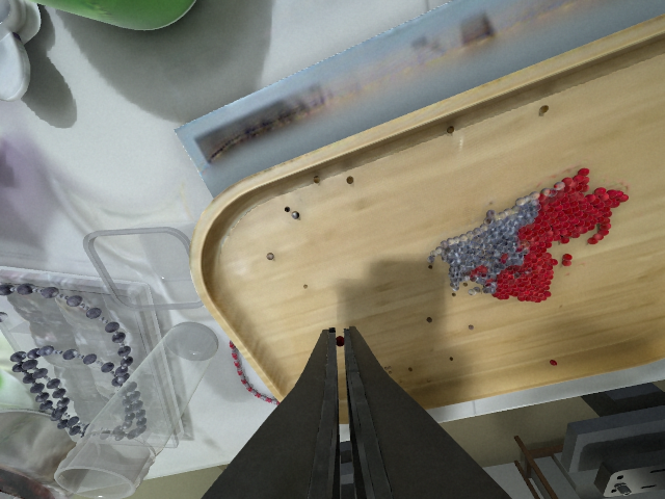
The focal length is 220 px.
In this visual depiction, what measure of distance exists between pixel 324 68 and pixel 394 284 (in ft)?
0.388

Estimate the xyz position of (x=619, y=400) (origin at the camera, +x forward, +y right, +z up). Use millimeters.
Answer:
(287, 369, -194)

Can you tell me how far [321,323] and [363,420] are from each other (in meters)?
0.114

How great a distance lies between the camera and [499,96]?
0.090 metres

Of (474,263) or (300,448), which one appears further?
(474,263)

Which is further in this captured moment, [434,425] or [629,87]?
[629,87]

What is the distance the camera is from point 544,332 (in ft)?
0.526

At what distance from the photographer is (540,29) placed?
94 mm

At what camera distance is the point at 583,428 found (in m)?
0.261

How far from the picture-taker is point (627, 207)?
12.1 cm

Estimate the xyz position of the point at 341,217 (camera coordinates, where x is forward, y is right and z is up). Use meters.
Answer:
(0.122, 0.005, 0.017)

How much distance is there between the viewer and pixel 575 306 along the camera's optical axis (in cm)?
15.0

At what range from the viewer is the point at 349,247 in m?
0.130

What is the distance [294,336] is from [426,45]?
0.176m

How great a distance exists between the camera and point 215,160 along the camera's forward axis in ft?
0.375

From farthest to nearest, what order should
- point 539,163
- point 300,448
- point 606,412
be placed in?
point 606,412
point 539,163
point 300,448

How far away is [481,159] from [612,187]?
0.242 ft
